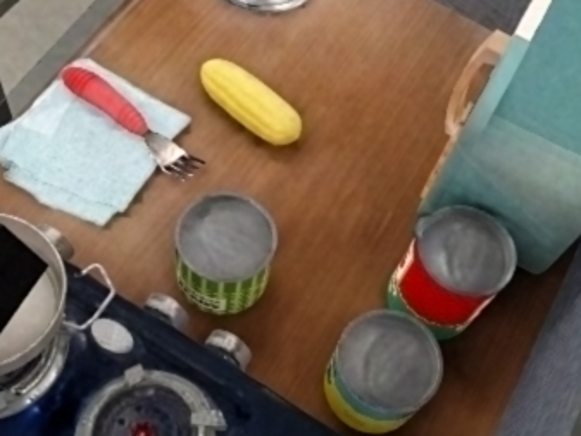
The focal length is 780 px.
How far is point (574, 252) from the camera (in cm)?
57.1
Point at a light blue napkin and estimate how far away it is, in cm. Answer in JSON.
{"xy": [74, 143], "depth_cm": 55.9}
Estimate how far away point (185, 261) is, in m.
0.47
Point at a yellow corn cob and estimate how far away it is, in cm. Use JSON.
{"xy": [252, 97], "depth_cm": 56.7}
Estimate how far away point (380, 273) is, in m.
0.55
